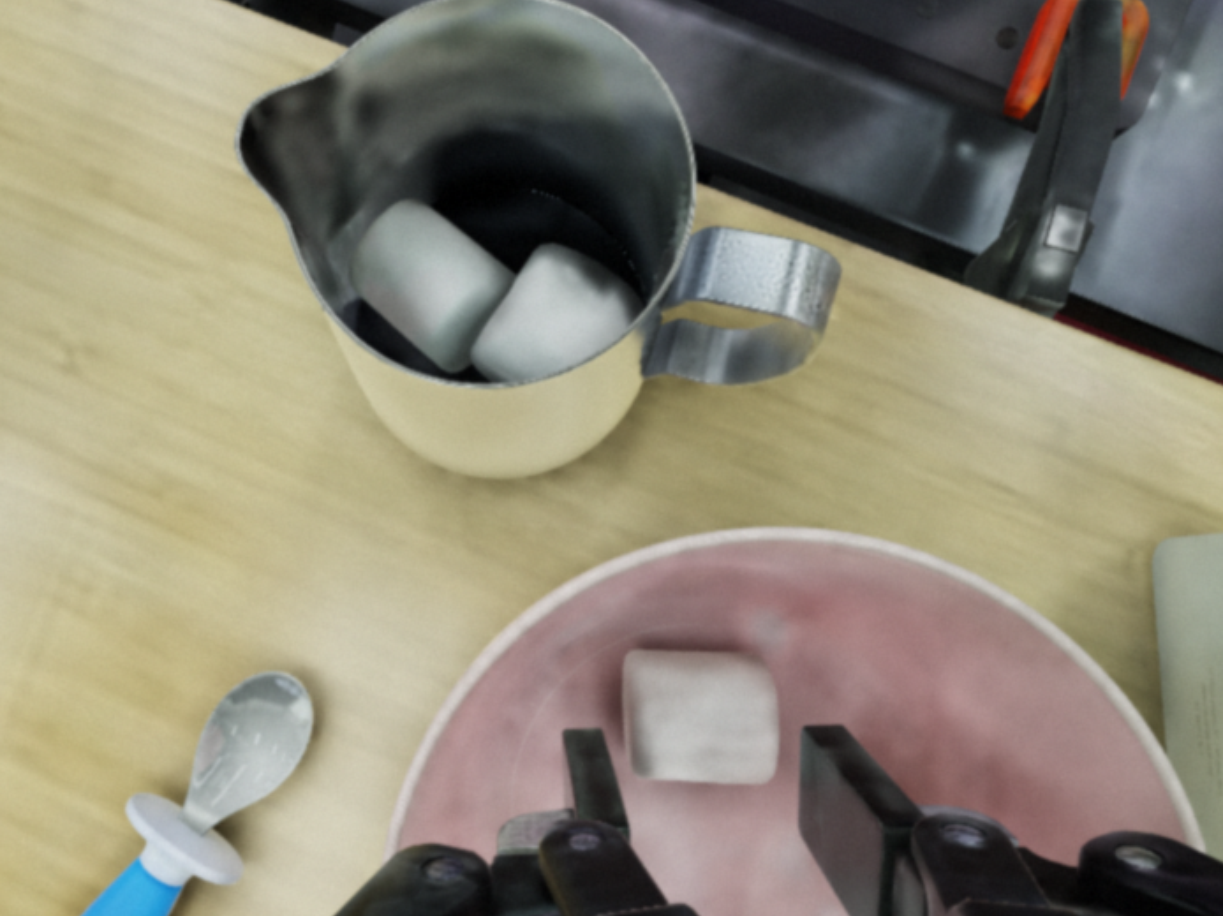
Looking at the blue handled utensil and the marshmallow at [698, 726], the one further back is the blue handled utensil.
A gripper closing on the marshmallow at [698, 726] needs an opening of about 3.3 cm.
